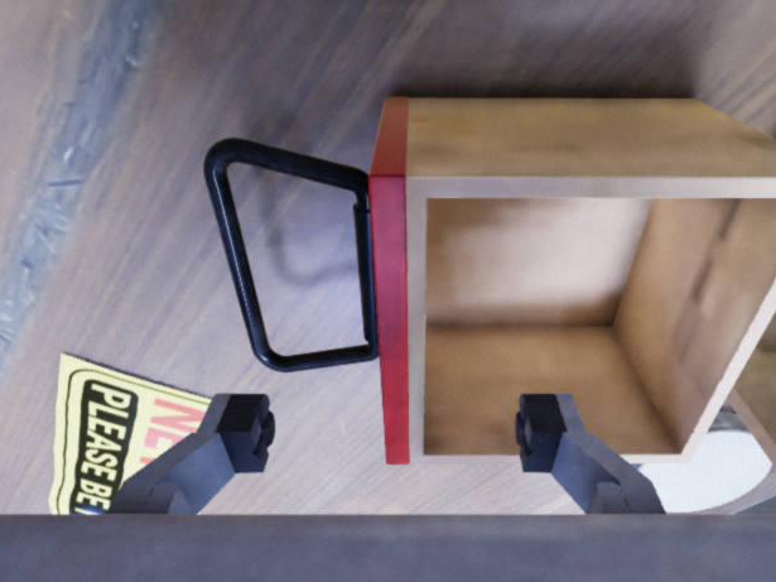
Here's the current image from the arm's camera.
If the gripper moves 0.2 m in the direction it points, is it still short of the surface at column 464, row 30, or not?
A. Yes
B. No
B
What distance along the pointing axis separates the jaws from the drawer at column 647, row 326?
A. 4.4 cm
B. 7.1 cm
B
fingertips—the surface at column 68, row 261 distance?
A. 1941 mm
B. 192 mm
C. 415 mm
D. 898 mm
B
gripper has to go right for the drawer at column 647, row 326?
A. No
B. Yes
B
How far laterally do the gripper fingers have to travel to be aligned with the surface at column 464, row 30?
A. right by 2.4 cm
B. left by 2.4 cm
A
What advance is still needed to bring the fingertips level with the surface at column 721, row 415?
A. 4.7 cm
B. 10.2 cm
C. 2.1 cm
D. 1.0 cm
B
